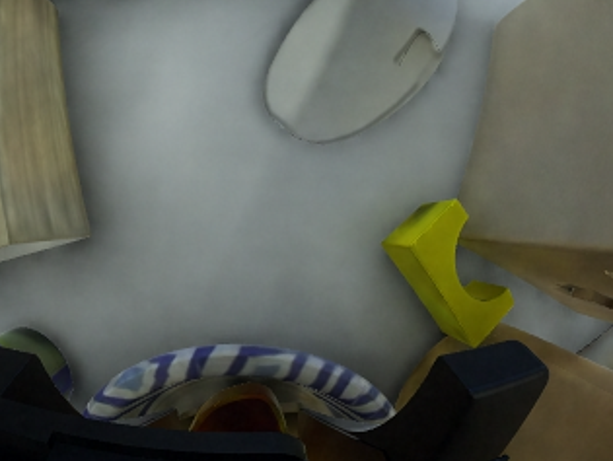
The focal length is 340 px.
<question>How far into the scene is the yellow block at pixel column 442, row 222, counting from the camera?</question>
<answer>13.0 cm</answer>
<question>How far from the camera would you say the wooden box at pixel column 26, row 131 is?</question>
<answer>9.2 cm</answer>
<question>whats closer to the camera the spot at column 45, row 279 or the spot at column 569, row 345</question>
<answer>The spot at column 45, row 279</answer>
<question>Find the distance between the spot at column 290, row 137 and the camera.</question>
<answer>14.9 cm</answer>
